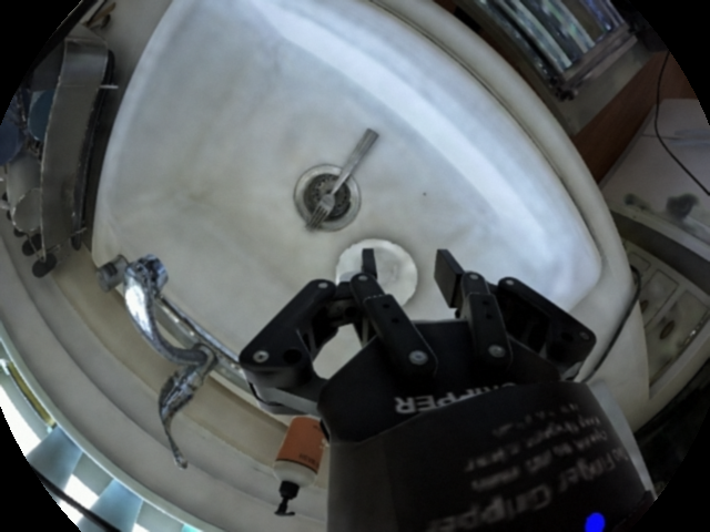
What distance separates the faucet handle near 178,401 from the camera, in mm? Maybe 245 mm.
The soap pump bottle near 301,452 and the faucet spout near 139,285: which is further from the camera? That's the soap pump bottle.
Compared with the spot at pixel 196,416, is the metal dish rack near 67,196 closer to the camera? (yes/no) yes
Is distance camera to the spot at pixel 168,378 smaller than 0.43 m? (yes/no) yes
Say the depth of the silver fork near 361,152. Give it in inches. About 15.3 in.
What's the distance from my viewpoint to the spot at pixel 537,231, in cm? Depth: 24.4 cm.
